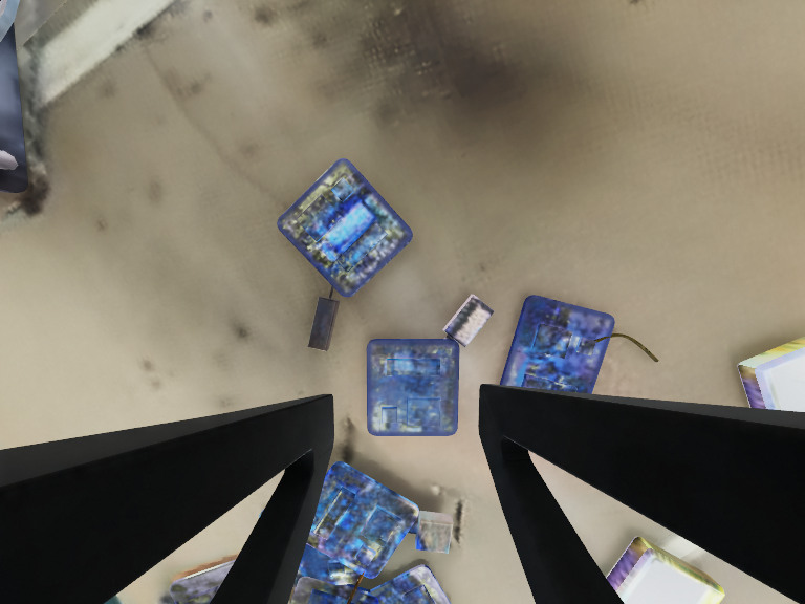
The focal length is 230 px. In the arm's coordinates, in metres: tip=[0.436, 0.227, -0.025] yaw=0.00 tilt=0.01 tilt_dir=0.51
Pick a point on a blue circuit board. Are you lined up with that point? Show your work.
Blue circuit board: pixel (410, 370)
Where the gripper would land: (405, 393)
Error right in the picture: about 0.001 m
Error up in the picture: about 0.008 m
Picture right, in the arm's axes = (cos(yaw), sin(yaw)) = (cos(0.00), sin(0.00)) = (1.000, 0.000)
Picture up, in the arm's axes = (-sin(yaw), cos(yaw)) = (0.000, 1.000)
Move = error right * picture right + error up * picture up = 0.001 * (1.000, 0.000) + 0.008 * (0.000, 1.000) = (0.001, 0.008) m
Target = tip + move = (0.436, 0.227) + (0.001, 0.008) = (0.437, 0.235) m
Length of the move = sqrt(0.001^2 + 0.008^2) = 0.008 m
Lined up (within 0.02 m)? 0.008 < 0.02, so yes
